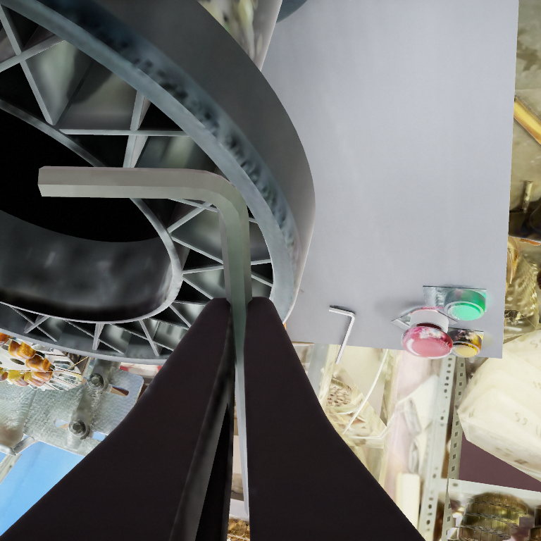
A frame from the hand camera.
Lateral offset direction of the green button at (462, 310) relative to the TCP: left or right?
=> right
Tell me how much farther the gripper must advance to line up with the green button at (462, 310). (Unit: cm)
=> 26.4
How far should you strafe to line up with the silver hex key at (352, 315) in cm? Count right as positive.
=> 7.1
Compute the distance from the fingertips to the yellow button at (469, 349). (Unit: cm)
=> 44.0
How far from the tips of my gripper is the red button at (427, 347) in cm?
=> 40.9
By how much should the gripper move forward to bring its tips level with the silver hex key at (352, 315) in cm?
=> 30.6
